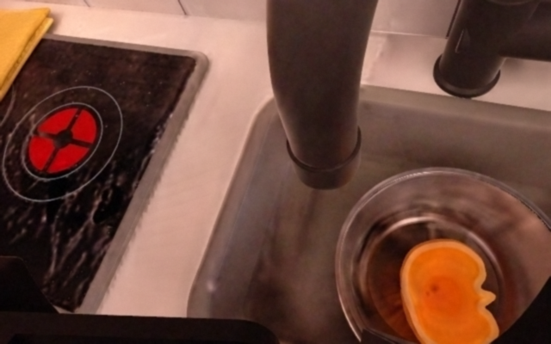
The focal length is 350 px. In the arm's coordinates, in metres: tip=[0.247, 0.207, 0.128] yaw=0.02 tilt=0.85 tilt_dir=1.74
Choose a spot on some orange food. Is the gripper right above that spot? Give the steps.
Orange food: at (448, 312)
Spot straight below the gripper: (302, 331)
Error right in the picture ≈ 0.084 m
Error up in the picture ≈ 0.012 m
Picture right, in the arm's axes = (cos(yaw), sin(yaw)) = (cos(0.02), sin(0.02)) = (1.000, 0.020)
Picture up, in the arm's axes = (-sin(yaw), cos(yaw)) = (-0.020, 1.000)
Move = error right · picture right + error up · picture up = 0.084 · (1.000, 0.020) + 0.012 · (-0.020, 1.000) = (0.084, 0.014) m
Goal = tip + move = (0.247, 0.207) + (0.084, 0.014) = (0.331, 0.221) m
Distance to move = √(0.084² + 0.014²) = 0.085 m
Lined up (within 0.02 m)? 0.085 ≥ 0.02, so no
